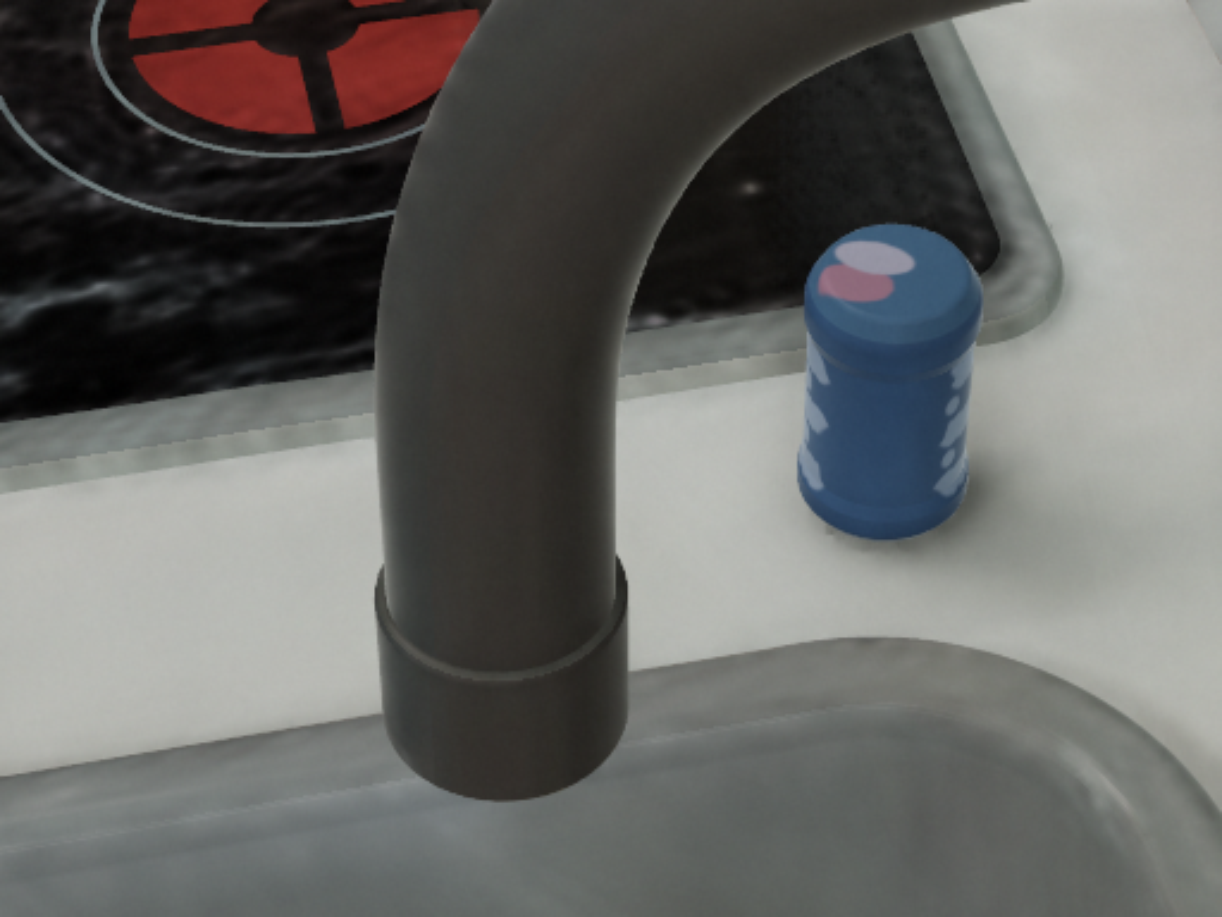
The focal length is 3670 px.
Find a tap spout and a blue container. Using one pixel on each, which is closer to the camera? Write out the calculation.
Tap spout: at (483, 242), depth ≈ 29.0 cm
Blue container: at (889, 390), depth ≈ 44.2 cm
Depths: 29.0 < 44.2
Closer: tap spout
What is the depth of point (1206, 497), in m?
0.467
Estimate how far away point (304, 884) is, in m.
0.432
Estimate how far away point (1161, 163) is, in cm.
51.4
